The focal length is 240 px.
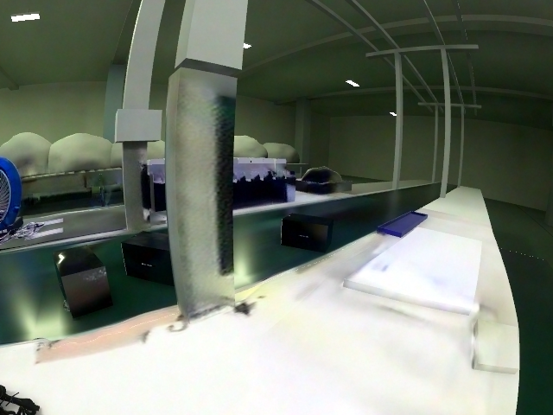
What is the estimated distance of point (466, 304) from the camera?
0.926ft

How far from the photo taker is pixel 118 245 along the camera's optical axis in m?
0.510

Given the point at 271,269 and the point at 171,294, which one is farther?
the point at 271,269

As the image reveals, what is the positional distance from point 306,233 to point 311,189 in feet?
2.975

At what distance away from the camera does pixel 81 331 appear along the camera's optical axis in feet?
0.707

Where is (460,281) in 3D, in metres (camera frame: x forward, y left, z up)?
(0.357, -0.361, -0.145)

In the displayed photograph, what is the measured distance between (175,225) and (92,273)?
0.163m

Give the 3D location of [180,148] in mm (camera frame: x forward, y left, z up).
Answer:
(237, 103, 63)

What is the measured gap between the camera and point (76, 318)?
0.235 m

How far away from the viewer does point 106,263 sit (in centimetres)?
41.4

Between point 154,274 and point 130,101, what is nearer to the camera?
point 154,274

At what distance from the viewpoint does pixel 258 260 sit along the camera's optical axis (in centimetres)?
50.2

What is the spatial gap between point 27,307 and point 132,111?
0.530m

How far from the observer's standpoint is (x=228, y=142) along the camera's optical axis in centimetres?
27.7

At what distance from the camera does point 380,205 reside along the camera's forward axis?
118.6 centimetres

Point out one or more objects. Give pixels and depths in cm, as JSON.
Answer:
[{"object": "closed black box", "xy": [79, 296], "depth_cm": 23.8}, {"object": "grey metal post", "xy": [197, 153], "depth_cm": 25.2}]

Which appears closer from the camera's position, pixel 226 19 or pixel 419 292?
pixel 226 19

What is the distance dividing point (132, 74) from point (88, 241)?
0.479 meters
